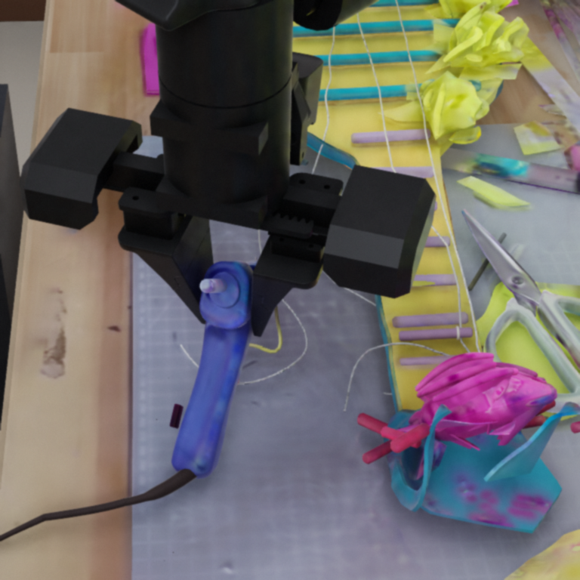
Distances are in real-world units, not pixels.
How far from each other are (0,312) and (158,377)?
232 mm

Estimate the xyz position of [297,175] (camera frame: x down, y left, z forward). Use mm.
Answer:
(-54, -4, 596)

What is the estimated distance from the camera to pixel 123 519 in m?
0.624

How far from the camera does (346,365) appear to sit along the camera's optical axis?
2.331ft

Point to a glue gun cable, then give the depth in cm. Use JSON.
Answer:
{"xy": [155, 491], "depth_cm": 61.0}

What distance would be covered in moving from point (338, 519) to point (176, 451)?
8.7cm

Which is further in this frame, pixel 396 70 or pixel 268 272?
pixel 396 70

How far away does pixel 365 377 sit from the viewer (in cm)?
70.4

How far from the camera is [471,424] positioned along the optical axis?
569 millimetres

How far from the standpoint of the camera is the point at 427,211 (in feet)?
1.859

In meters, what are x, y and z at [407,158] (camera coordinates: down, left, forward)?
(-0.084, -0.075, 0.809)

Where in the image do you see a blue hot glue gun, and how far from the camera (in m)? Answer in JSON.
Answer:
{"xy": [220, 368], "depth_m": 0.625}

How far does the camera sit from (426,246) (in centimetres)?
74.9

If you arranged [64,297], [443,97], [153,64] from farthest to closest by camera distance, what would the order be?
1. [153,64]
2. [443,97]
3. [64,297]

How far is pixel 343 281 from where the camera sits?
56.1 cm

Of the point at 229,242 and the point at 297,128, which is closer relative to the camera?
the point at 297,128

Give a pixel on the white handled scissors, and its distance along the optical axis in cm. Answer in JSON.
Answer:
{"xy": [511, 271], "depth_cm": 75.3}

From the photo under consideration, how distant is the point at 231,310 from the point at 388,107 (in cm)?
28.6

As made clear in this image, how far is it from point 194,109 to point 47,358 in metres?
0.239

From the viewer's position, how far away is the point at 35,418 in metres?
0.674
